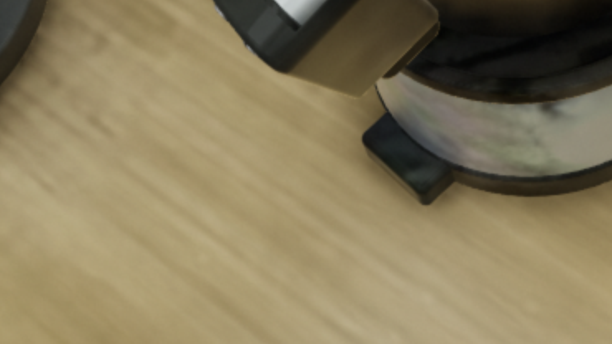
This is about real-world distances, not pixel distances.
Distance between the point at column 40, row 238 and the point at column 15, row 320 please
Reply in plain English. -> The segment joining the point at column 40, row 238 and the point at column 15, row 320 has a length of 3.2 cm.
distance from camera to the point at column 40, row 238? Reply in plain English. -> In camera coordinates, the point at column 40, row 238 has a depth of 40.6 cm.
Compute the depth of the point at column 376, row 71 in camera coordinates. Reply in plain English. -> The camera is separated from the point at column 376, row 71 by 23.7 cm.
